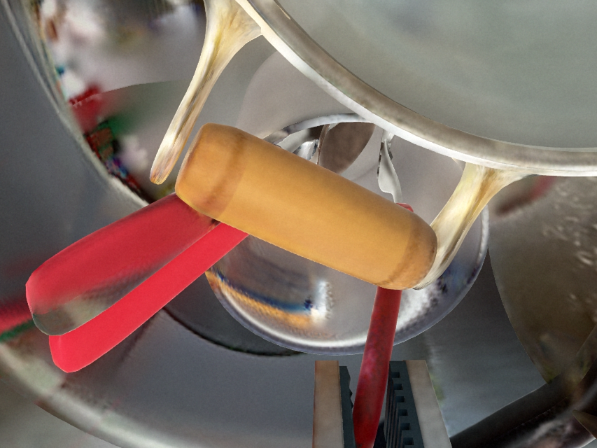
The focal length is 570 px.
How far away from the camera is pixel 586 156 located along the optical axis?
0.144 meters

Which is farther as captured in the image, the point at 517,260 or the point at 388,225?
the point at 517,260

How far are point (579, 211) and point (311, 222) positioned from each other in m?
0.151

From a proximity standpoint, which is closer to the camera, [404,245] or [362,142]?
[404,245]

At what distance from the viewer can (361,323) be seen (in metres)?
0.206

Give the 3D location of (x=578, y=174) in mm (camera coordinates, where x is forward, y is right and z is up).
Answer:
(146, 73, 13)

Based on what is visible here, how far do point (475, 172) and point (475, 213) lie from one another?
1.1 centimetres

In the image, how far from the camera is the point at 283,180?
0.135 metres

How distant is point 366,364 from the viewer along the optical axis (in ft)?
0.462

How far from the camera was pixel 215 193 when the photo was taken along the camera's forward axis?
0.131 metres

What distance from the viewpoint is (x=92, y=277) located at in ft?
0.412

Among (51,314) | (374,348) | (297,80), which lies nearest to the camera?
(51,314)

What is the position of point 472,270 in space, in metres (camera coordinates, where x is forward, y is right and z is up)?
(0.181, 0.056, -0.015)

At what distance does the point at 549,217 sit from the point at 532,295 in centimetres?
4.4

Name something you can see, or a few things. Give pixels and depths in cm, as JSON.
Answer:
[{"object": "pot", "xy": [390, 247], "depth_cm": 14.5}, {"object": "red handled cutlery", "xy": [129, 247], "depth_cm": 13.4}]

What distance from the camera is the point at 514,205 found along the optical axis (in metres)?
0.228

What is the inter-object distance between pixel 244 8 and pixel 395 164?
0.150 meters

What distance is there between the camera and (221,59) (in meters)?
0.126
